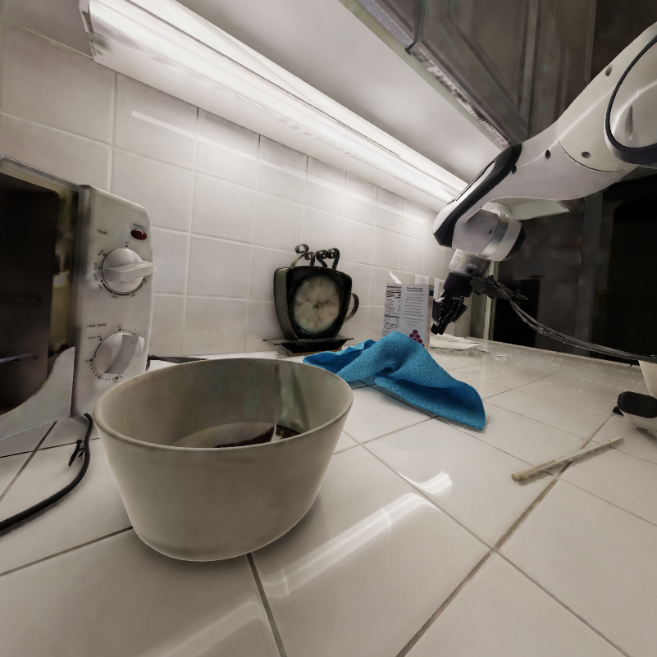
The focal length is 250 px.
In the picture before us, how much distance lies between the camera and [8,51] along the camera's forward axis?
30.4 cm

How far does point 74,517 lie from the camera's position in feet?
0.53

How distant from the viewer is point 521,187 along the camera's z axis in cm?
33.6

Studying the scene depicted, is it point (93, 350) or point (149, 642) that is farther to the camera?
point (93, 350)

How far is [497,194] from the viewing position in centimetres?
37.2

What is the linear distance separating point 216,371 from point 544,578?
240 millimetres

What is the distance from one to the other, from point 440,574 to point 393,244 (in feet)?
2.36

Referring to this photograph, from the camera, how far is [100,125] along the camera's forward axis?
0.36 meters

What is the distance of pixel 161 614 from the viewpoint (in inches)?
4.77

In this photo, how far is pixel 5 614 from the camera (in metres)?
0.12

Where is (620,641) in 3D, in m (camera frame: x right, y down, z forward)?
(0.120, 0.123, 0.116)

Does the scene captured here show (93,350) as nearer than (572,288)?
Yes

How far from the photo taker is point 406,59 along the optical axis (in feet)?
1.02

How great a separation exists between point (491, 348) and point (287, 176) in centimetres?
79.1

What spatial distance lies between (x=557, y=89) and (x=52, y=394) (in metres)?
1.09

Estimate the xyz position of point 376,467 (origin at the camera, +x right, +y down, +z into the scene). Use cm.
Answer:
(4.0, 10.2, 21.3)

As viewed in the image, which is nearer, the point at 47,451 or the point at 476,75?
the point at 47,451
